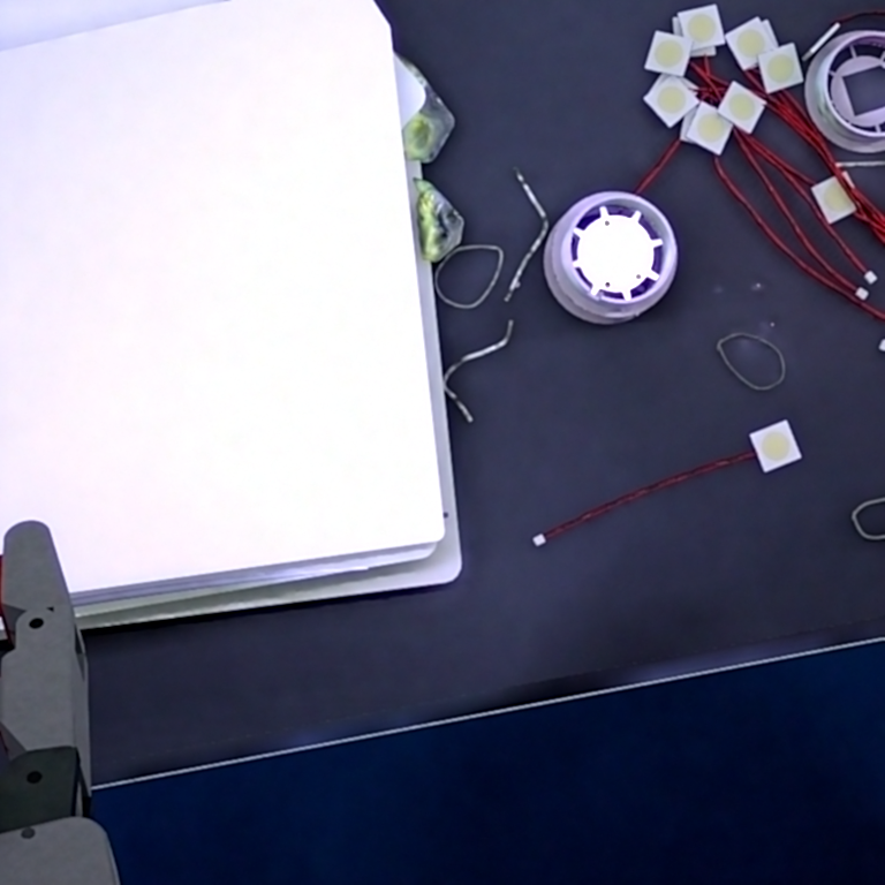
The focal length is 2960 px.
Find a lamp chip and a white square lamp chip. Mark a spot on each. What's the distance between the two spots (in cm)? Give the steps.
Lamp chip: at (667, 60), depth ≈ 138.3 cm
White square lamp chip: at (772, 447), depth ≈ 137.9 cm
Difference across the image ≈ 18.8 cm
Depth difference = 138.3 − 137.9 = 0.4 cm
Total distance = √(difference across the image² + depth difference²) = √(18.8² + 0.4²) = 18.8 cm
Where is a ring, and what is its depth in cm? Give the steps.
Location: (841, 136)
Edges: (844, 34), (844, 148)
Size in pixels = 148 − 34 = 114 px
True size ≈ 5.4 cm
Distance = focal length × true size ÷ size in pixels = 2960 × 5.4 ÷ 114 = 140.2 cm
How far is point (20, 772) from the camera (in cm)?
108.6
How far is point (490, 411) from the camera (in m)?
1.369
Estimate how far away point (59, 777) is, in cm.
108.3
